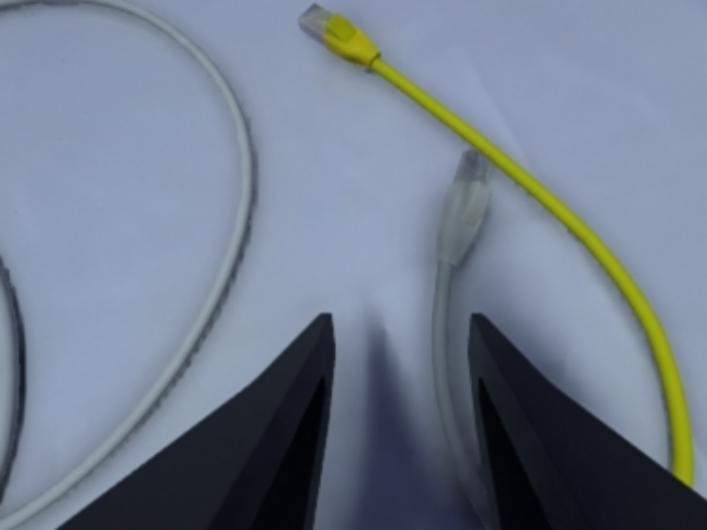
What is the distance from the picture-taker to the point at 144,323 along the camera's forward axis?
16.5cm

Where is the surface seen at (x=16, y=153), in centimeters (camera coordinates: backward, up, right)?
(-18.4, 5.1, -13.7)

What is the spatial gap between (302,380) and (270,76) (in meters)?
0.144

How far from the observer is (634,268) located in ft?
0.479

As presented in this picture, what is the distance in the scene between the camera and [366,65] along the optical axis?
0.543 ft

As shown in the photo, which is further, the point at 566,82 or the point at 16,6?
the point at 16,6

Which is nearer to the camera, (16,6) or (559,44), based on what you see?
(559,44)

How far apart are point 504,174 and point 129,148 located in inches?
6.08

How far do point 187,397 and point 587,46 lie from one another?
212mm

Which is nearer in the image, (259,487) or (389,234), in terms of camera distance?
(259,487)

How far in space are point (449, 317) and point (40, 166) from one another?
175 mm

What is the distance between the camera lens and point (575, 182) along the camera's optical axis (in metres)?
0.153

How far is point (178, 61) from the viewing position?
0.601 feet

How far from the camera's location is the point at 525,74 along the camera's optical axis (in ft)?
0.535

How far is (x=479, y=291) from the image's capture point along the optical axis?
0.152 meters

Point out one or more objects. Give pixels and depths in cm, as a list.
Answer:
- yellow cable plug (334, 27): 16.0 cm
- light gray cable plug (459, 206): 14.1 cm
- yellow network cable (383, 70): 16.5 cm
- gray network cable (440, 381): 14.0 cm

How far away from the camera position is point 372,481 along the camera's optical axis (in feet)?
0.483

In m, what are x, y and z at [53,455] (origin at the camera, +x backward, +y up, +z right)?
(-0.161, -0.059, -0.096)
